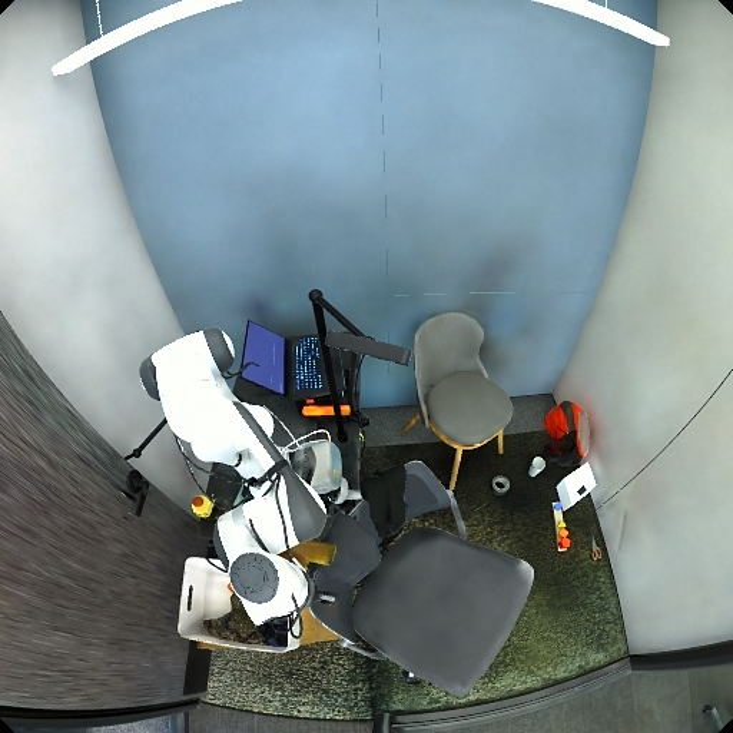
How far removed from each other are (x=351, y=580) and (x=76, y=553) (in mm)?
832

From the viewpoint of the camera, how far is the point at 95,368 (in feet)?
3.52

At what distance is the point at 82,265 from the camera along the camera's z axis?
3.215 feet

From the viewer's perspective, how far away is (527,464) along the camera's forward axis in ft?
6.57

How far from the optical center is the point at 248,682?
1.20 meters

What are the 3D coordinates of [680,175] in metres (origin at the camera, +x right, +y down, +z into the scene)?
(1.302, -0.792, 0.872)

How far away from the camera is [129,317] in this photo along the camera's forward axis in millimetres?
1309

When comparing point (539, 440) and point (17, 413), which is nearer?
point (17, 413)

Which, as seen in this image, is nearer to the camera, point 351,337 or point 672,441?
point 351,337

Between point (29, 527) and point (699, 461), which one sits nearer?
point (29, 527)

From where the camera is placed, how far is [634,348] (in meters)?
1.40

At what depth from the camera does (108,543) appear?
83.0cm

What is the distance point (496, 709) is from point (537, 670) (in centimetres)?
30.6

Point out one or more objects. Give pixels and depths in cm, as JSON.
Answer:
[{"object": "black cloth", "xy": [388, 488], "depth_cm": 78.3}, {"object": "grey chair", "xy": [435, 617], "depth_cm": 88.0}, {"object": "white basket", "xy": [204, 590], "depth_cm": 99.1}, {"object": "white carton", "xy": [567, 497], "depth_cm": 172.0}, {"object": "laptop", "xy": [272, 360], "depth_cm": 142.3}]

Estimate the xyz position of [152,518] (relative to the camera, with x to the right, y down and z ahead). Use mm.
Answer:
(-834, 594, 1098)

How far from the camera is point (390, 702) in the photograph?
3.719ft

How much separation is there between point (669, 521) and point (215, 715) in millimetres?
2430

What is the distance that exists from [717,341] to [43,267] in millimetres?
2433
